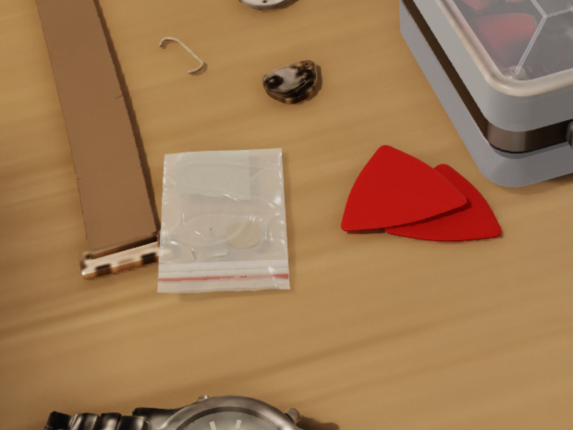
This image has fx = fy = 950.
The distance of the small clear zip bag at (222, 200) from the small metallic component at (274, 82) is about 6.0 cm.
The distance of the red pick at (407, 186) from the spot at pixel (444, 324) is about 5.1 cm.
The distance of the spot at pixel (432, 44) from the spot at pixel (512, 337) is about 10.3 cm.
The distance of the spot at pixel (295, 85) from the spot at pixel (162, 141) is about 5.2 cm.
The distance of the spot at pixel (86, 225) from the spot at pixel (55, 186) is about 2.6 cm.
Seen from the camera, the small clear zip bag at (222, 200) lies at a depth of 30.7 cm.
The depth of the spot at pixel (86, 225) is 31.1 cm.
